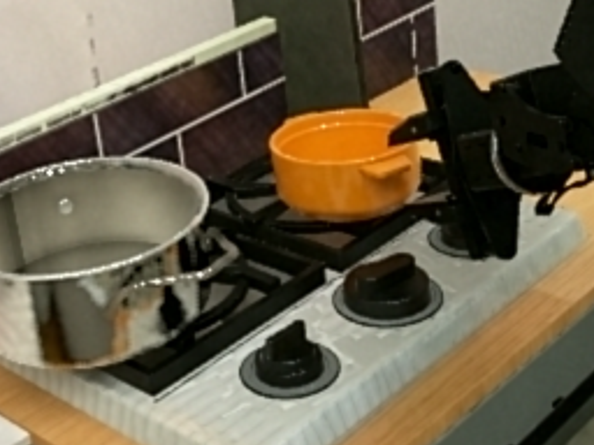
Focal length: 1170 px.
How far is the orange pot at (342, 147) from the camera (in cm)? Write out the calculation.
Actual span ~ 8.7 cm
Edge pixels: (274, 173), (419, 157)
Span in pixels = sqrt((419 - 274)**2 + (173 - 157)**2) = 146 px
Distance from the camera = focal length * actual span / span in pixels = 1170 * 8.7 / 146 = 69.7 cm
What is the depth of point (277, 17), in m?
0.888
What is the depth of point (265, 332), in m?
0.636
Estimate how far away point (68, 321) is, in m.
0.578
